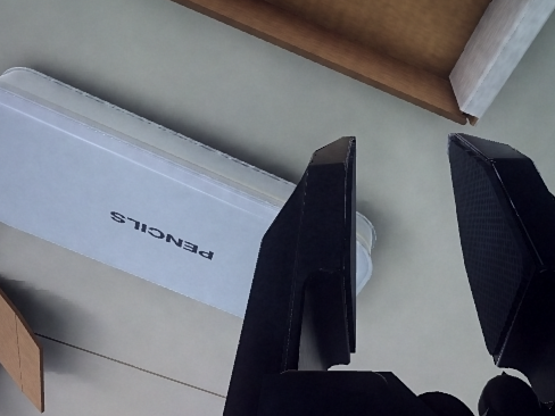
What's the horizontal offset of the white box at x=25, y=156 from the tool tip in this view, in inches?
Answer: left by 6.4 in
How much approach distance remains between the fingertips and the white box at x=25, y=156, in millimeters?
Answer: approx. 57 mm
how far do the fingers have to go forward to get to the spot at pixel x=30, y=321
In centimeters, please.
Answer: approx. 8.1 cm
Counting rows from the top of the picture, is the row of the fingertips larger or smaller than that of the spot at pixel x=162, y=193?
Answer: smaller
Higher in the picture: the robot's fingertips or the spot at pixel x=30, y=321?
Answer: the robot's fingertips
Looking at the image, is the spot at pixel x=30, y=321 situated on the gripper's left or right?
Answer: left
